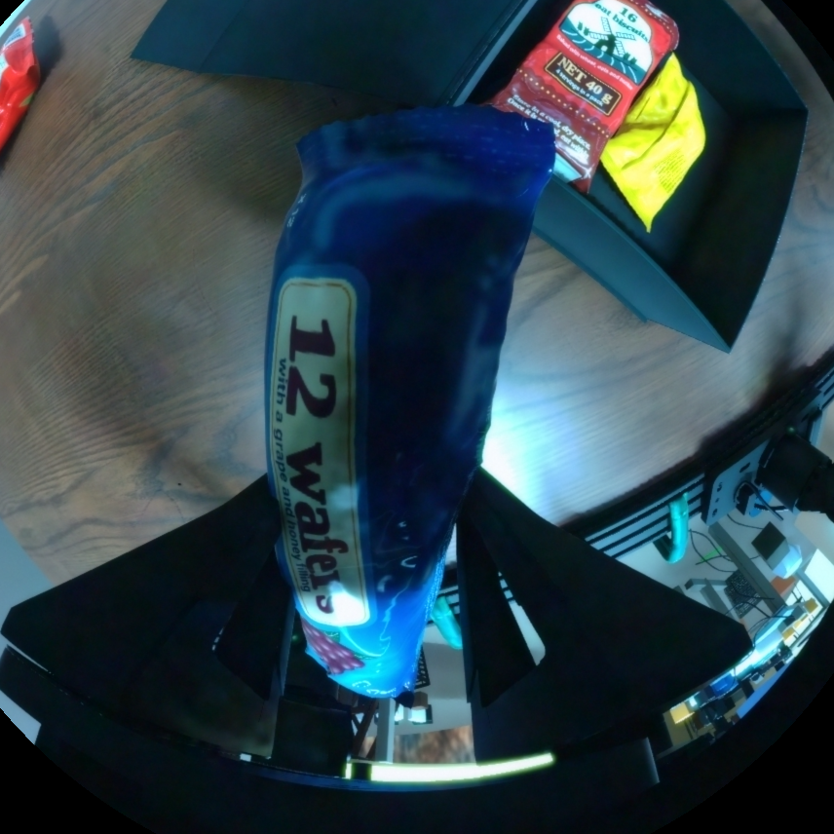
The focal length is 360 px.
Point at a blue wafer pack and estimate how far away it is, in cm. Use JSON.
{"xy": [444, 235], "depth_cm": 5.0}
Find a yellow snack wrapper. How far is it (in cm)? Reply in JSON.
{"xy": [649, 154], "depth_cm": 14.5}
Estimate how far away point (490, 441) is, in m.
0.239
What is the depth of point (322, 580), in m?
0.071
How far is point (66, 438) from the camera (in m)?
0.241
